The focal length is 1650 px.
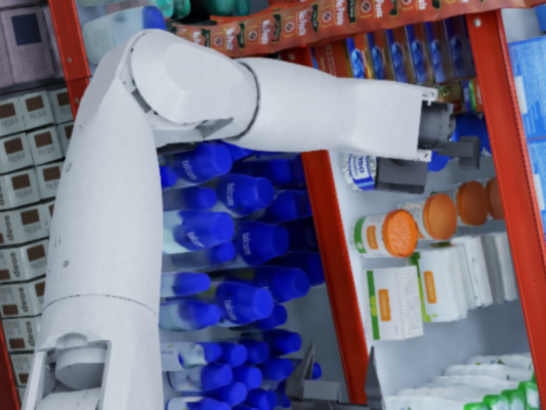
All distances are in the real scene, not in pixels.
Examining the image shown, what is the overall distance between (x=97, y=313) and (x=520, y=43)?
2.439ft

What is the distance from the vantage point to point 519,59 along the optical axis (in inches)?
81.24

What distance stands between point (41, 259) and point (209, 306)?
35.0cm

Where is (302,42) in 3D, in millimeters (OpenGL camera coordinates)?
(40, 217, -2213)

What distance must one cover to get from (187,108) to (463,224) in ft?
2.597

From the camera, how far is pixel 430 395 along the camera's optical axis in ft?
7.652

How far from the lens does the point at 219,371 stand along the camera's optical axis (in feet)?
7.938

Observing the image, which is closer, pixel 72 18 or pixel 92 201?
pixel 92 201

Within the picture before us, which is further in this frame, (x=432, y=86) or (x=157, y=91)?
(x=432, y=86)

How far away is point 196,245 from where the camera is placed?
2378mm

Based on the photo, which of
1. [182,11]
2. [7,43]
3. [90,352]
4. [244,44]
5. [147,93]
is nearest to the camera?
[90,352]

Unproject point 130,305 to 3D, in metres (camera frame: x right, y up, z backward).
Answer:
(-0.137, -0.097, -1.592)

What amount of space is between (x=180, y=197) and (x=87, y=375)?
2.850 ft

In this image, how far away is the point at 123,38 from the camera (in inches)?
92.97

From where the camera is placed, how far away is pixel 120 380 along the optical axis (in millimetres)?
1542

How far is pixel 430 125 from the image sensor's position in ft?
6.742

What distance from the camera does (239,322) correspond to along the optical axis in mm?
2418
